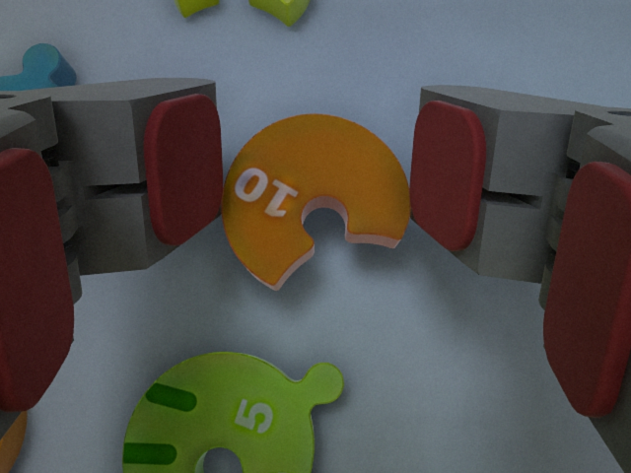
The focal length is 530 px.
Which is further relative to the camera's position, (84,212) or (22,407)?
(84,212)

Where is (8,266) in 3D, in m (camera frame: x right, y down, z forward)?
(-0.035, 0.003, 0.062)

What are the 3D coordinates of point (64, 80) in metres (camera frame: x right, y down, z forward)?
(-0.080, -0.050, 0.174)

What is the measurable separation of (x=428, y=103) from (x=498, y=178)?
2.9 cm

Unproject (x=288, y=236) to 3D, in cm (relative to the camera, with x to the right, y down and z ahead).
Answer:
(-0.7, 0.0, 14.0)

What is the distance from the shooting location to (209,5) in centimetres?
18.6

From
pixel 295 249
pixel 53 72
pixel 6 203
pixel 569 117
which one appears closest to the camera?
pixel 6 203

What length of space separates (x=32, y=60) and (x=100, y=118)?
91 mm

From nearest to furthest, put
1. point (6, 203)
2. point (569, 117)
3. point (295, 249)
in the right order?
point (6, 203) < point (569, 117) < point (295, 249)

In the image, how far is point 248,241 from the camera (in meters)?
0.140

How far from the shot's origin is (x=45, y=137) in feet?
0.291

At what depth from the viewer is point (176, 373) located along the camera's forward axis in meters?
0.147

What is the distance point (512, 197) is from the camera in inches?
4.31

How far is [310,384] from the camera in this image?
14.6 cm

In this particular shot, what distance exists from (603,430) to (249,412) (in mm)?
99

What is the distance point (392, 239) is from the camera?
0.141 m

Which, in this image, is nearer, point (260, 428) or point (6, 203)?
point (6, 203)

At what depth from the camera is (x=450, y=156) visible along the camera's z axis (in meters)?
0.113

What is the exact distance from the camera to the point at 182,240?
0.390 feet

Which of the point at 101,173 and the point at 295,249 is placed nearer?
the point at 101,173

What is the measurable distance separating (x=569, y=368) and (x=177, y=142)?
8.4cm

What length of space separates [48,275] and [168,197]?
0.133ft
